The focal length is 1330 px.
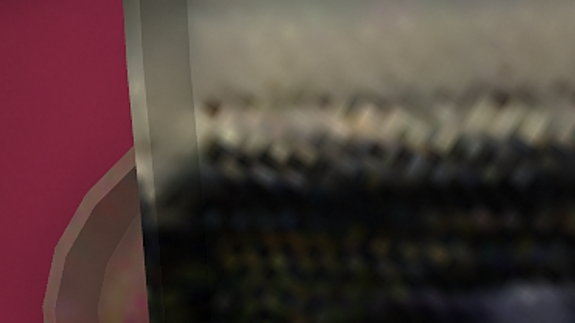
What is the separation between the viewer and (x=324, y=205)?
178 mm

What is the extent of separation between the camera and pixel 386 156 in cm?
17.5

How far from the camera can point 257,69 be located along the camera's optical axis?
17.9cm

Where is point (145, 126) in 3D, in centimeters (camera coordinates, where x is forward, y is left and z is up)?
(17.6, 1.8, 0.5)

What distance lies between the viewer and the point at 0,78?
242mm

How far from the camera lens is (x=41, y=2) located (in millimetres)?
240

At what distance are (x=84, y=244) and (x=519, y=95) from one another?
0.078m

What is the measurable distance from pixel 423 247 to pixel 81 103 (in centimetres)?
8.6

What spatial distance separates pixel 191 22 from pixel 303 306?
0.041 m

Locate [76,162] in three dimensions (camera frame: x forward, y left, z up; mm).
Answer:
(237, 37, 0)

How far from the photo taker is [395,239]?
0.175 meters

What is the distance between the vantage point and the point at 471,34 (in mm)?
171

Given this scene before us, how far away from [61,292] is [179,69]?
5.1 cm

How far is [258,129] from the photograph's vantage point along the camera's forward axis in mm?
179

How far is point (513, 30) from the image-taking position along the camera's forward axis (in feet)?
0.556

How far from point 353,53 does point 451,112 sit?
0.049 feet

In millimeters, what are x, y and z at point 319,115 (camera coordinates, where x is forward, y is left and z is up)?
(177, -4, 6)

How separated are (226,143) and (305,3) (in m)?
0.022
